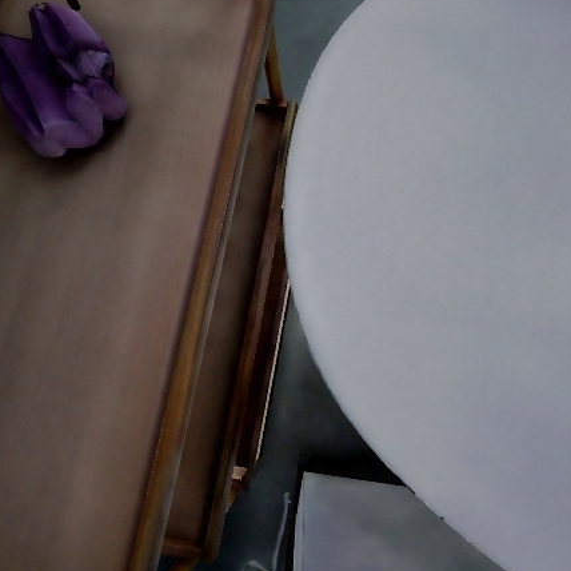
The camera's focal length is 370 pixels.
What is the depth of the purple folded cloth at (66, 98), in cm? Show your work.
Actual size ~ 11.9 cm
Edges: (30, 26), (90, 145)
Size in the image = sqrt((90 - 30)**2 + (145 - 26)**2) = 133 px
Depth = focal length * actual size / size in the image = 370 * 11.9 / 133 = 33.1 cm
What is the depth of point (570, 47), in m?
0.271
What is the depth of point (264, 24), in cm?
34.8
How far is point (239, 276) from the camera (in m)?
0.569
